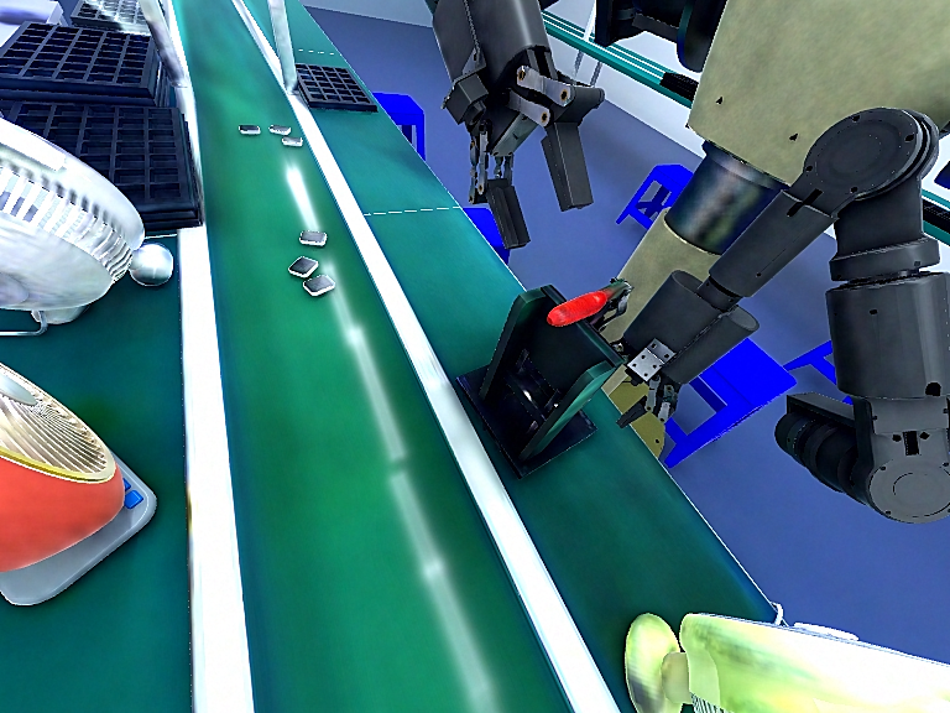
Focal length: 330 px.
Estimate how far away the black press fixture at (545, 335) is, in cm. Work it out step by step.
Real size: about 13.9 cm
Endpoints: (519, 294), (588, 402)
Size in the image = sqrt((588 - 519)^2 + (402 - 294)^2) = 128 px
Depth = focal length * real size / size in the image = 330 * 13.9 / 128 = 35.8 cm
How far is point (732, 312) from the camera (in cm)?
34.1
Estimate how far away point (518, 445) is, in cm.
48.5
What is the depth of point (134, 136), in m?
0.725
